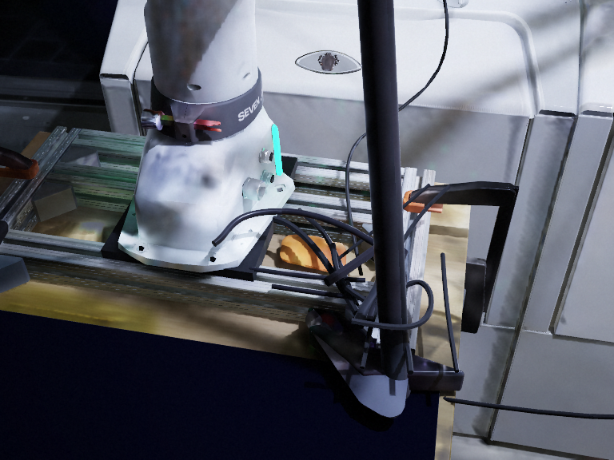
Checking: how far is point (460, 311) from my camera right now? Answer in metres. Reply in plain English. The distance between the lens and point (460, 311) is 0.786 metres.
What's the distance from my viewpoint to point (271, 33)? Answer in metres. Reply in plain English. Seen from the camera, point (271, 33) lies at a depth of 1.063 metres.
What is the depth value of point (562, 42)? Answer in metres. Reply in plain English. Looking through the camera, point (562, 42) is about 1.019 metres away.
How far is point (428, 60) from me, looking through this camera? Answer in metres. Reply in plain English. The distance from the camera to point (428, 60) is 1.026 metres.
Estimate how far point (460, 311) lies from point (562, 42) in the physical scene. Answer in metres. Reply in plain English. The vector from point (562, 42) to point (460, 311) has a length of 0.460 metres.
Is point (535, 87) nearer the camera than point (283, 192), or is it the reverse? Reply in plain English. When point (535, 87) and point (283, 192) are compared by distance to the camera, the closer is point (283, 192).
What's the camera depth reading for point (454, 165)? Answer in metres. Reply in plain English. Looking through the camera, point (454, 165) is about 1.074 metres away.
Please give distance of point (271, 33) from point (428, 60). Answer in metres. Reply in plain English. Measured point to point, point (271, 33) and point (428, 60) are 0.231 metres apart.
